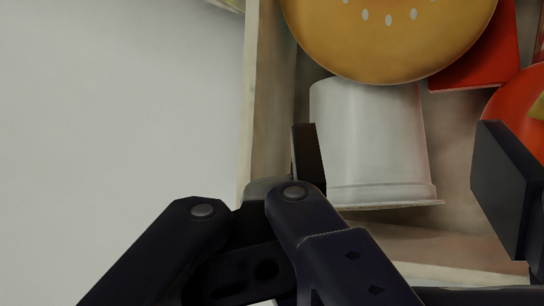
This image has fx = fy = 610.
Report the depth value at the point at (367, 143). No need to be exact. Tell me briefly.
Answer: The point at (367, 143) appears at a camera distance of 0.20 m.
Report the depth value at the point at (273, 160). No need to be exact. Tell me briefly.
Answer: The point at (273, 160) appears at a camera distance of 0.22 m.
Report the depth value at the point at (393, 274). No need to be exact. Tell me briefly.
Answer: The point at (393, 274) appears at a camera distance of 0.09 m.
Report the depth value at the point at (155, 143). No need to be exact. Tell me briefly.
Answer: The point at (155, 143) appears at a camera distance of 0.26 m.
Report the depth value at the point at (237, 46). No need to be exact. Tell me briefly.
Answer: The point at (237, 46) appears at a camera distance of 0.25 m.
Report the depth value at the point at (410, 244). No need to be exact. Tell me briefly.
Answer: The point at (410, 244) appears at a camera distance of 0.20 m.
